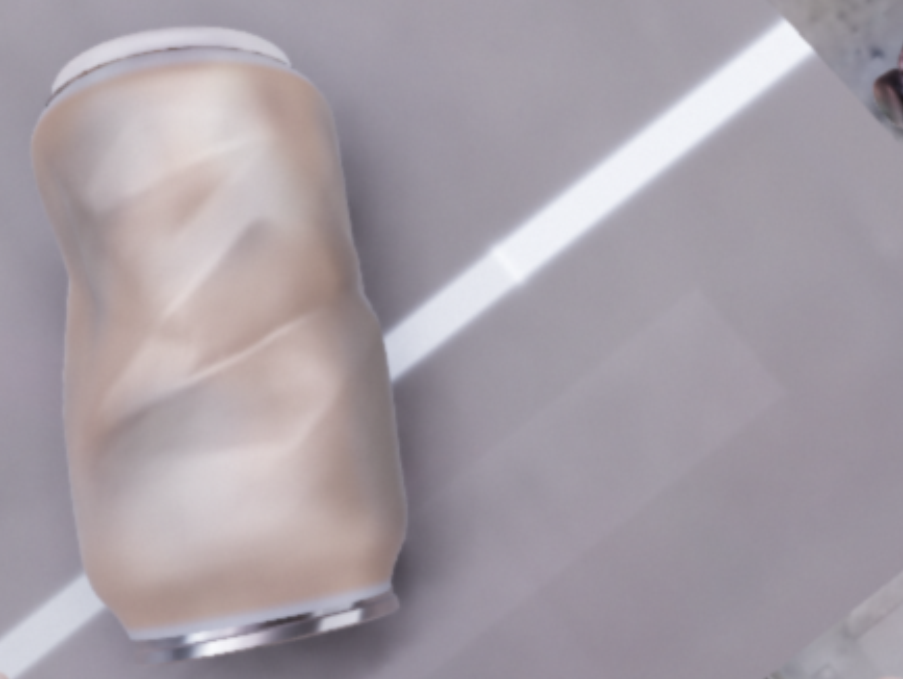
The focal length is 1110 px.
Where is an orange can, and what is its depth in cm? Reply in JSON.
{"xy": [263, 450], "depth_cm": 20.1}
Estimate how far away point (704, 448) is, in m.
0.255
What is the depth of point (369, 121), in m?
0.274
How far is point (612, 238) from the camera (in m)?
0.264
